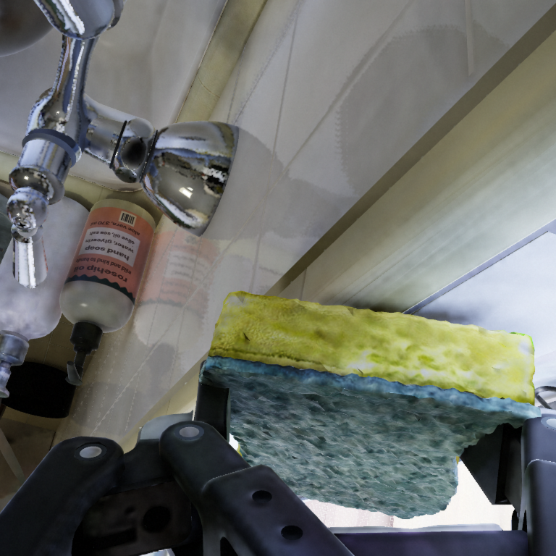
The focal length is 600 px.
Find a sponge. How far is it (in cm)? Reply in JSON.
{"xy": [334, 435], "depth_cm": 15.6}
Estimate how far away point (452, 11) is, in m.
0.125
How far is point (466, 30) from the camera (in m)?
0.116
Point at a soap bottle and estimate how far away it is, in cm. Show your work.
Location: (117, 254)
Edges: (90, 322), (126, 201)
Span in pixels = √((126 − 90)² + (322 − 201)²) = 126 px
Physical span ≈ 12.6 cm
Depth = focal length × physical span ÷ span in pixels = 600 × 12.6 ÷ 126 = 60.0 cm
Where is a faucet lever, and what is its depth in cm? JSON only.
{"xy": [27, 239], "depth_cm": 30.5}
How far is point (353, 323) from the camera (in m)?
0.137
